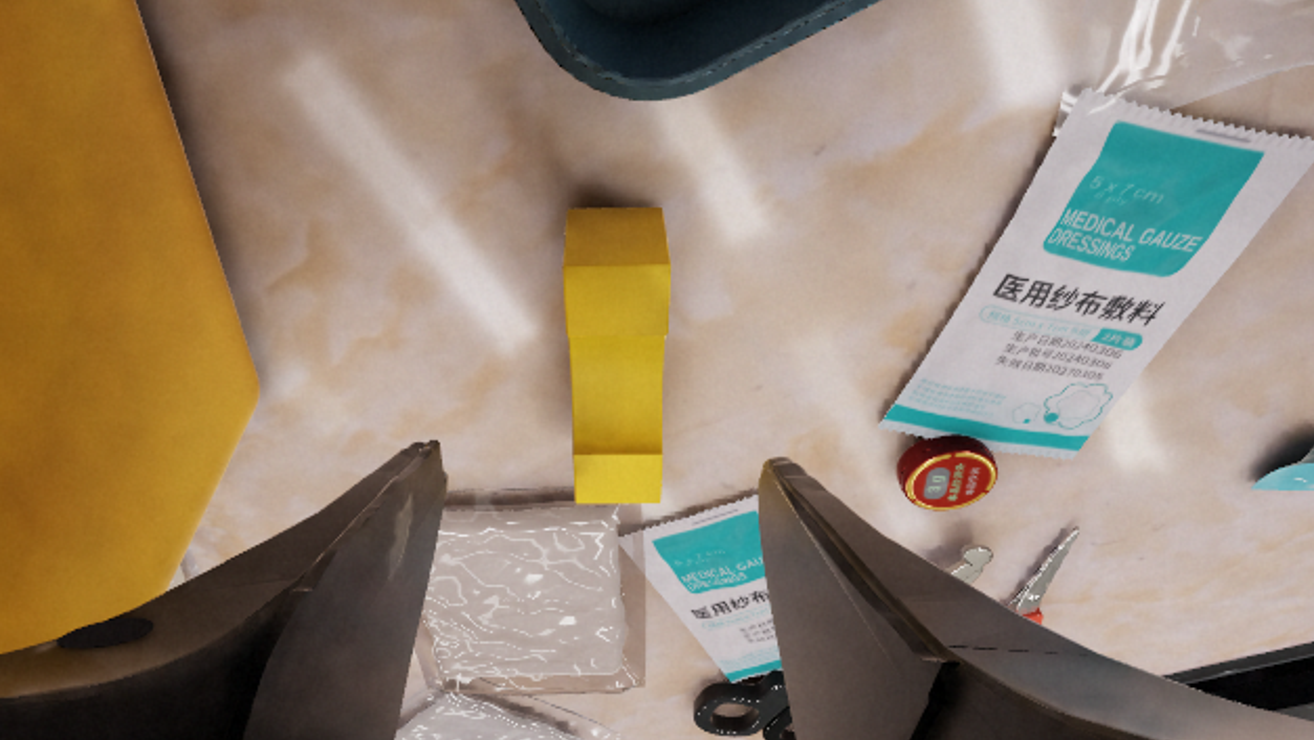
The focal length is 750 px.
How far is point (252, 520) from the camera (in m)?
0.253
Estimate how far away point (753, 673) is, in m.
0.292
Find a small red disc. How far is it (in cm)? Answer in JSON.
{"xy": [923, 481], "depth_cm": 21.9}
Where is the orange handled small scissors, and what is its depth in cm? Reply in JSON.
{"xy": [1025, 598], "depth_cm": 25.7}
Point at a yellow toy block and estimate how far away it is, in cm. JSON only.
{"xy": [612, 386], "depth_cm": 18.9}
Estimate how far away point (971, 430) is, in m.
0.215
